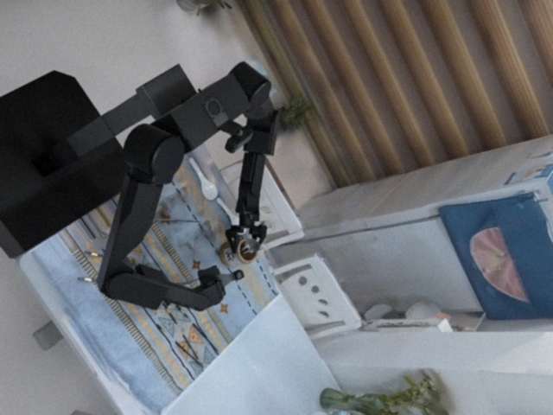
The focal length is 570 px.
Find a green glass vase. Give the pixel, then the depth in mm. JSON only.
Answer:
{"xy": [359, 405], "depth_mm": 2205}

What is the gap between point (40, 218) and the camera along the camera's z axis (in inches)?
88.04

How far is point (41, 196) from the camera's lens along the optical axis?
88.66 inches

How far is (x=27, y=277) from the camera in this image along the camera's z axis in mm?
1698

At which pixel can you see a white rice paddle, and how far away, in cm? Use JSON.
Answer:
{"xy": [206, 189], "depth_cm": 216.3}

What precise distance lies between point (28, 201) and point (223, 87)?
42.17 inches

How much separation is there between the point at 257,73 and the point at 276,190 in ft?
1.98

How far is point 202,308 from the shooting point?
5.518 feet

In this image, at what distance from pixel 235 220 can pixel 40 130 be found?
2.843ft

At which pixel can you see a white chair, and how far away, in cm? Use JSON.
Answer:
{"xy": [320, 269], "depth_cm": 229.6}

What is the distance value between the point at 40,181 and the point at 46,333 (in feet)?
2.10

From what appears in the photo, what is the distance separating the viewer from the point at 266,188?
7.245 feet

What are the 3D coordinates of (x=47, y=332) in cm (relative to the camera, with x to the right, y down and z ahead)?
(-95.6, 52.2, 239.0)

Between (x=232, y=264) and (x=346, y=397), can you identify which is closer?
(x=232, y=264)

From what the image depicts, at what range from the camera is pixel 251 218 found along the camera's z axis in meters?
2.07

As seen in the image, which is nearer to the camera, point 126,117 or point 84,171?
point 126,117

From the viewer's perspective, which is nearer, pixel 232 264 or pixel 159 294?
pixel 159 294

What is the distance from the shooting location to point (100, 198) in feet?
7.92

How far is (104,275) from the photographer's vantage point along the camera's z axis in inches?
59.72

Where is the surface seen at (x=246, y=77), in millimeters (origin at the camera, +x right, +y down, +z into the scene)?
(-87, -380, 1672)
